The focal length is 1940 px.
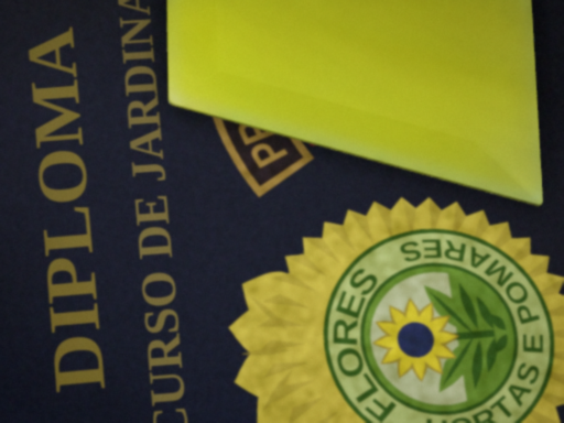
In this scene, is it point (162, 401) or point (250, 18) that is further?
point (250, 18)

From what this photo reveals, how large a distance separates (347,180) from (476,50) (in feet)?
0.16

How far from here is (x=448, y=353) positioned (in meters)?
0.48

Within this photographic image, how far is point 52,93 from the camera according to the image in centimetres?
49.8

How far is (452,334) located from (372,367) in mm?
22

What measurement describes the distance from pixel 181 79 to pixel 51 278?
0.204ft

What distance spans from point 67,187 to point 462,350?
0.11 m

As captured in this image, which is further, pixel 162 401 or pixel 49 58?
pixel 49 58

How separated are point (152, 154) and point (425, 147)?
2.76 inches

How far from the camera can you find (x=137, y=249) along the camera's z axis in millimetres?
484

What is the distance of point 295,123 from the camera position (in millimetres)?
496

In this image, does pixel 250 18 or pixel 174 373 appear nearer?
pixel 174 373

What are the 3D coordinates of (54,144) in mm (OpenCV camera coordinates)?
(-58, -17, 492)

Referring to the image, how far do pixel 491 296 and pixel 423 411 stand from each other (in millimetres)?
35

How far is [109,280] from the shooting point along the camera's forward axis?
48.0cm

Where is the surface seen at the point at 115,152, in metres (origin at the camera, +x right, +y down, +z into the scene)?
(-0.043, -0.015, 0.493)

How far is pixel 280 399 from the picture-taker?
47.2 cm

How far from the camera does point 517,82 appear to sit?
19.88 inches

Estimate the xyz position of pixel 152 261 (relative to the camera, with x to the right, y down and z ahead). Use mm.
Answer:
(-32, 13, 483)

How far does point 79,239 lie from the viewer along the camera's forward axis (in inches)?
19.03

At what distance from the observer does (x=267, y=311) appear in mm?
480
